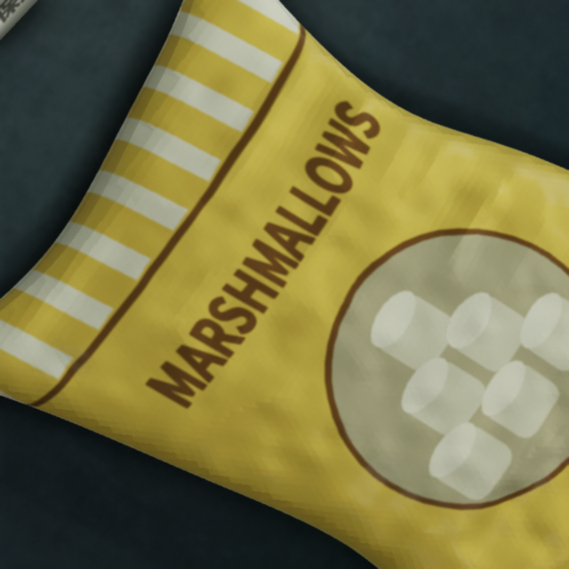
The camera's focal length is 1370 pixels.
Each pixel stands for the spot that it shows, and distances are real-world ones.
What is the distance between the spot at pixel column 132, row 100 and the spot at pixel column 192, row 190, measured point to point? No need to be exact.
About 2 inches.
Distance between the spot at pixel column 0, row 524 and the spot at pixel column 373, row 484 please
No need to be exact.
About 5 inches.
Are the camera and the spot at pixel column 360, row 309 separated by more than 40 inches? Return a boolean.
False
Can you tell how far the spot at pixel column 132, row 100 is from the camera? No need to be exact.
About 20 inches.
What's the range from the camera to the spot at pixel column 0, row 524? No need to be exact.
About 19 inches.
The spot at pixel column 373, row 484 closer than 8 inches to the lens? Return a boolean.
False
What's the range from the camera to the spot at pixel column 192, row 373? No need to be exact.
About 18 inches.
What's the range from the camera to the spot at pixel column 136, row 116? No need to be exact.
About 19 inches.
